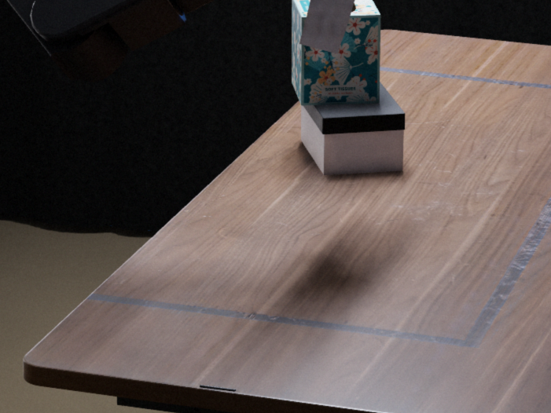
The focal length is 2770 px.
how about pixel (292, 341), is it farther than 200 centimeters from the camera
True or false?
true
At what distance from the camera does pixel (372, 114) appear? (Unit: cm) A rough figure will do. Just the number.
384
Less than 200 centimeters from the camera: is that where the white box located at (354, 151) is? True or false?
false
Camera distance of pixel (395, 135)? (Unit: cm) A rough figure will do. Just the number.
385
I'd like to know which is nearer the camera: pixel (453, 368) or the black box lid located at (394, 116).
pixel (453, 368)
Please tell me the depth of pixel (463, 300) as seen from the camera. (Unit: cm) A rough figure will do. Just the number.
342
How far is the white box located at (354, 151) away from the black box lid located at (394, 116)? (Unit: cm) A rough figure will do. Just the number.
7
